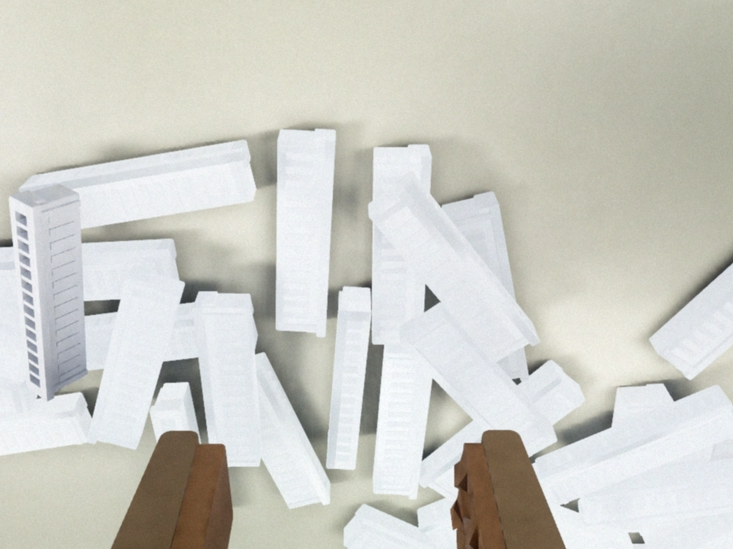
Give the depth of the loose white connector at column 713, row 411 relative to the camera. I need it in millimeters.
113 mm from the camera.
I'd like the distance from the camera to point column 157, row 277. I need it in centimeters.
That's 10.3 cm.
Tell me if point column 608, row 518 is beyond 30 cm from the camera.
nope
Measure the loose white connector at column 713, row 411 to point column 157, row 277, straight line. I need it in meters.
Just about 0.085 m.
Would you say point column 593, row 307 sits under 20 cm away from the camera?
yep
